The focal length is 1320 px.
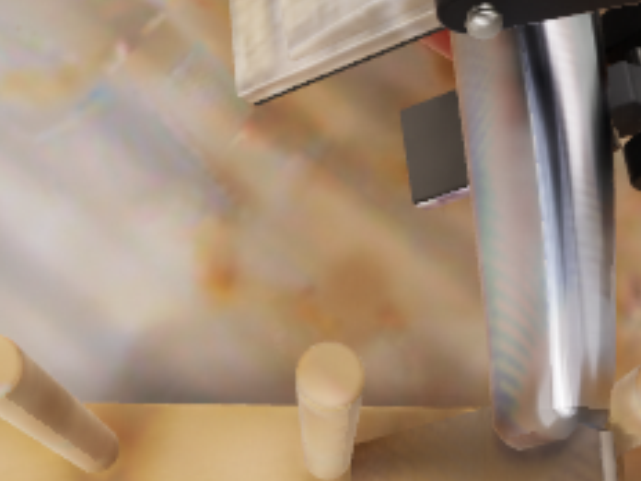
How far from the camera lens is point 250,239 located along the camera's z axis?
29.1cm

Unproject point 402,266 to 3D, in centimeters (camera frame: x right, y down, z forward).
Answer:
(1.8, 0.6, 28.8)

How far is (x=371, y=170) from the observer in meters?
0.295

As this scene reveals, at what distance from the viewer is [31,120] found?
300mm

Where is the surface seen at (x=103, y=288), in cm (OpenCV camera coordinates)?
(-4.7, 1.0, 28.7)

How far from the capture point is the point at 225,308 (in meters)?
0.286

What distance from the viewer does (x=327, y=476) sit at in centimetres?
25.4

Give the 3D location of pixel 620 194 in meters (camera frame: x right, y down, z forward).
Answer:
(0.066, -0.010, 0.293)

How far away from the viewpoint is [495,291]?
0.204 meters

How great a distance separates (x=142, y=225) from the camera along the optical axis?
29.2cm

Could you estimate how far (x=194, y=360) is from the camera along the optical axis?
283mm

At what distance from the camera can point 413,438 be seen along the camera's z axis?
236mm
